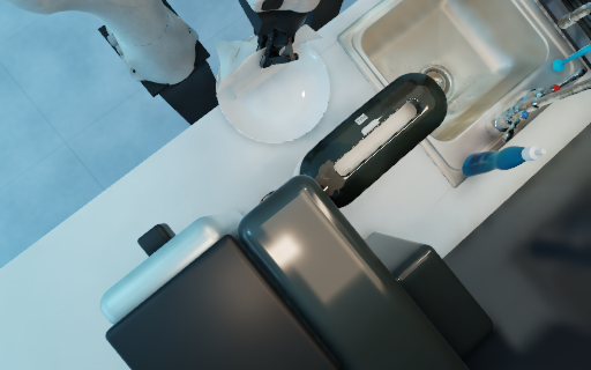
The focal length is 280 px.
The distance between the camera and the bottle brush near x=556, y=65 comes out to 72.3 cm.
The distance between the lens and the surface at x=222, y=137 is 65.0 cm.
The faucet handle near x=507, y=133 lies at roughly 61.0 cm from the camera.
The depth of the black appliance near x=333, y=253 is 34.3 cm.
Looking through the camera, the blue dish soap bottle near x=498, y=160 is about 57.4 cm away.
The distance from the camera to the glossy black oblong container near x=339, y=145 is 47.9 cm.
